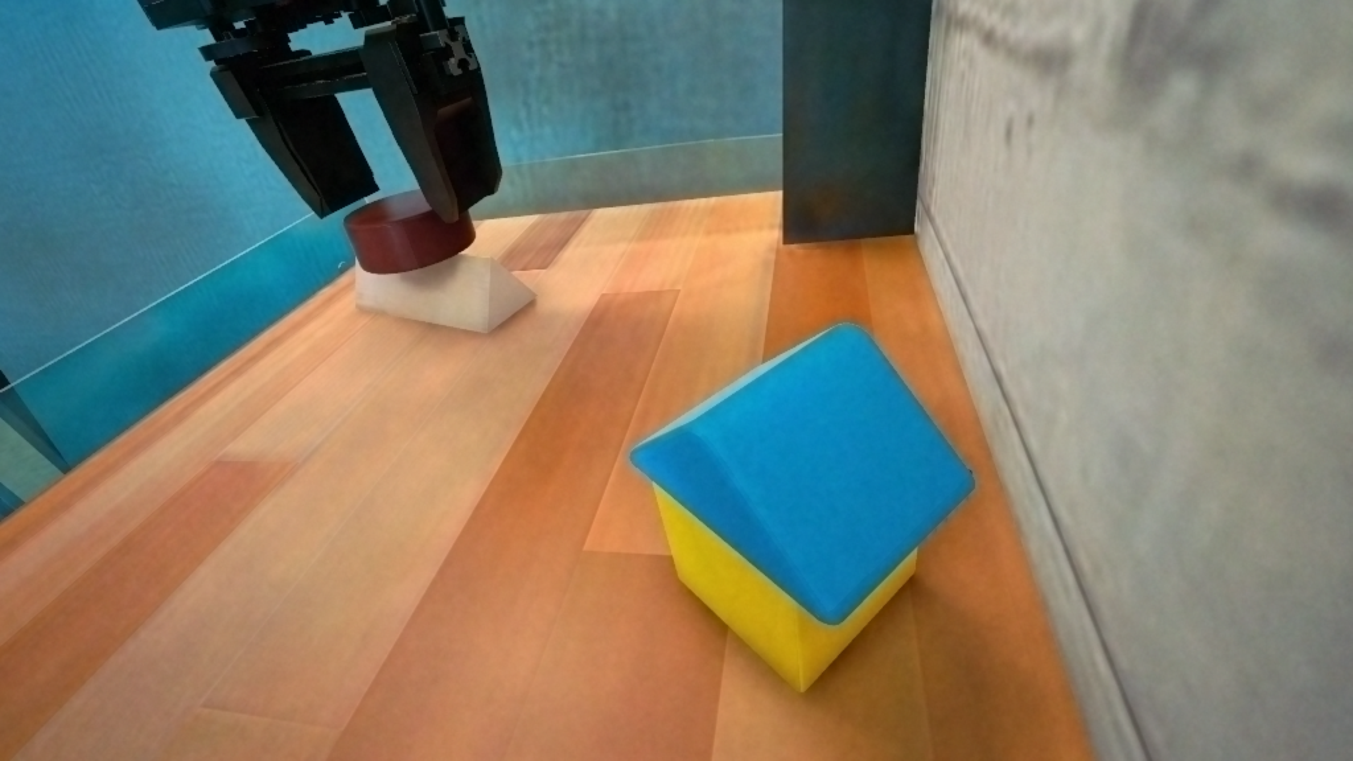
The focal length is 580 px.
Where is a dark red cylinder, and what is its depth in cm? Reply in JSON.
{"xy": [386, 221], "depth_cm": 18.2}
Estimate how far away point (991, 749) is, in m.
0.076
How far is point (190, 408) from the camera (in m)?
0.187
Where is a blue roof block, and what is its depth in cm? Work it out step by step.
Location: (825, 500)
Edges: (733, 381), (907, 556)
Size in the image = sqrt((907 - 733)**2 + (556 - 381)**2) = 247 px
Physical size ~ 2.9 cm
Distance from the camera = focal length * physical size / size in the image = 580 * 2.9 / 247 = 6.8 cm
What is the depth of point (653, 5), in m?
0.296
